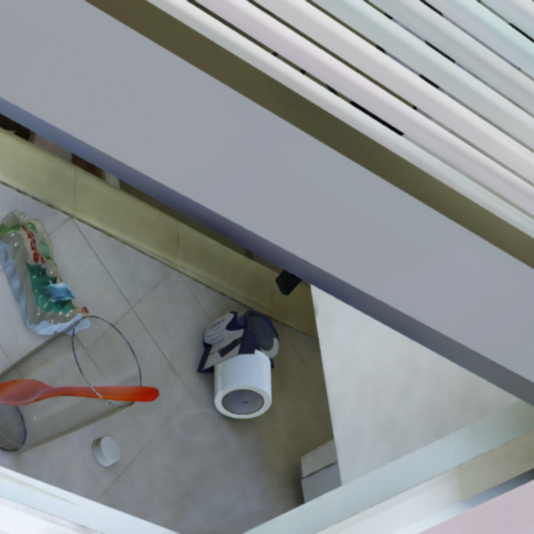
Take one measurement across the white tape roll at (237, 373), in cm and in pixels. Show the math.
True size ≈ 5.6 cm
Opposite edges: (214, 383), (270, 383)
Apparent size = 270 - 214 = 56 px
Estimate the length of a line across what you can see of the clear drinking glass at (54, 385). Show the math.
True size ≈ 8.0 cm
Opposite edges: (35, 347), (76, 430)
Apparent size = √((76 - 35)² + (430 - 347)²) = 93 px
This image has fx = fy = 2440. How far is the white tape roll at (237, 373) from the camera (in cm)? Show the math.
Depth = focal length × true size / apparent size = 2440 × 5.6 / 56 = 244.0 cm
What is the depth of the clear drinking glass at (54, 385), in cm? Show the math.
Depth = focal length × true size / apparent size = 2440 × 8.0 / 93 = 209.9 cm
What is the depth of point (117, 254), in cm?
243.3
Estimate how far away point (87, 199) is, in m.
2.42
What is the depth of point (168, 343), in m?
2.44
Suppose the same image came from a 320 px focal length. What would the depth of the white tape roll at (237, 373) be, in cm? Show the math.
Depth = focal length × true size / apparent size = 320 × 5.6 / 56 = 32.0 cm
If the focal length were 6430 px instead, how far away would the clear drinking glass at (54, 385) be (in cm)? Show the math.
Depth = focal length × true size / apparent size = 6430 × 8.0 / 93 = 553.1 cm
